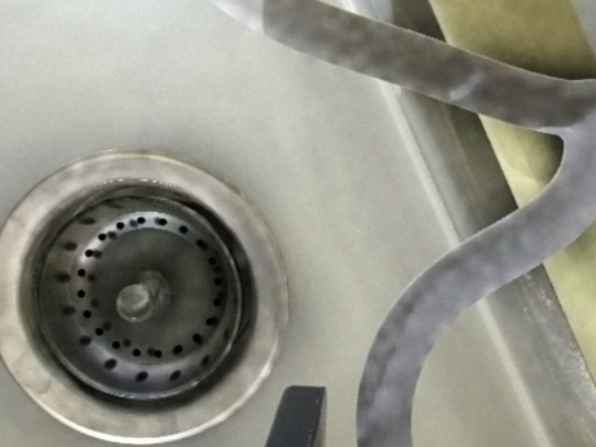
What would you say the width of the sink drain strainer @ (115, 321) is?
About 3.2 inches

